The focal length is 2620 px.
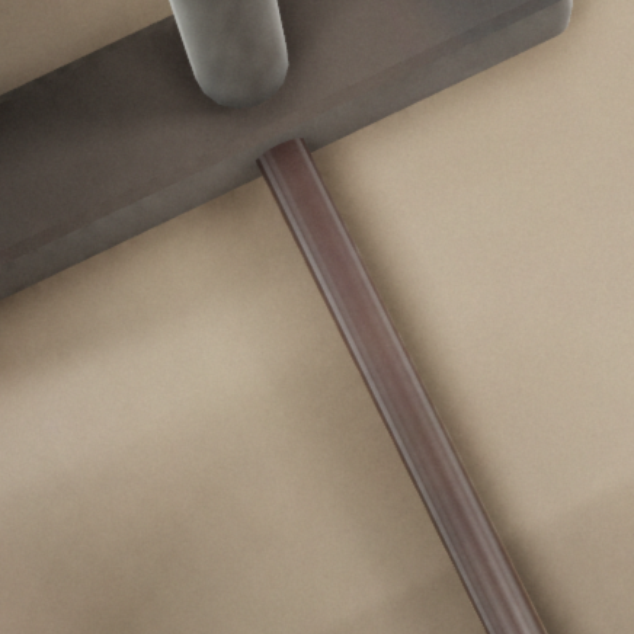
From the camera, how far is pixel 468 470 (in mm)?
366

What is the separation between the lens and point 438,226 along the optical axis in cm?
37.2

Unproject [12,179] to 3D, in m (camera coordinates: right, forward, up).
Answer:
(-0.041, 0.353, 0.018)

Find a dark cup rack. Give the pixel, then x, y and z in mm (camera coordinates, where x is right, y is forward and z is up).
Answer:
(255,45), at (-8, 328, 34)

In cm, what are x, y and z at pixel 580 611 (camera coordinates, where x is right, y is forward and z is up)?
(3.7, 36.2, -4.1)

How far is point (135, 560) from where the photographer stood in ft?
1.201

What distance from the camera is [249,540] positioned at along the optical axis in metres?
0.366

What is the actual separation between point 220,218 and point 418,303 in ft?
0.101

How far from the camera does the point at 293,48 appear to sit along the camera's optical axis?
0.354 meters

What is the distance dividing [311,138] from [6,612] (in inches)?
3.09

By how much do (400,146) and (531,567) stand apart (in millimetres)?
63

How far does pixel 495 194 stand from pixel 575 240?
1.3 cm

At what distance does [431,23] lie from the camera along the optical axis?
0.354 meters

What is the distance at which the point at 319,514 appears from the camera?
36.6 cm

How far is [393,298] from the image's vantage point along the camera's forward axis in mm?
371
